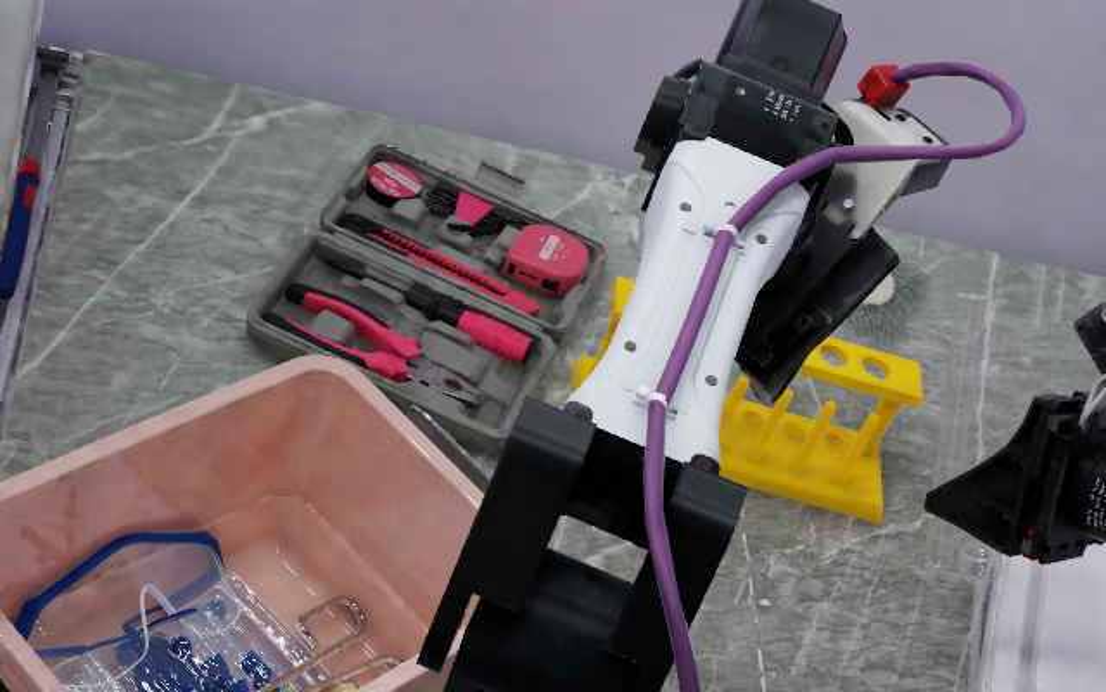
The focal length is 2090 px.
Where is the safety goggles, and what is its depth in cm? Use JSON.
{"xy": [83, 628], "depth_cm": 116.6}
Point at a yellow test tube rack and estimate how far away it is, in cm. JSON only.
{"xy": [768, 454], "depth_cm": 150.0}
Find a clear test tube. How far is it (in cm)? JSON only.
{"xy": [949, 424], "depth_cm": 132.7}
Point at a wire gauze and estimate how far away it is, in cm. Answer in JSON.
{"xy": [873, 298], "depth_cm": 168.6}
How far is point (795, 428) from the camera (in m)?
1.534
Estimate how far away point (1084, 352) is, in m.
1.734
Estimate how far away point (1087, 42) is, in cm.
165.7
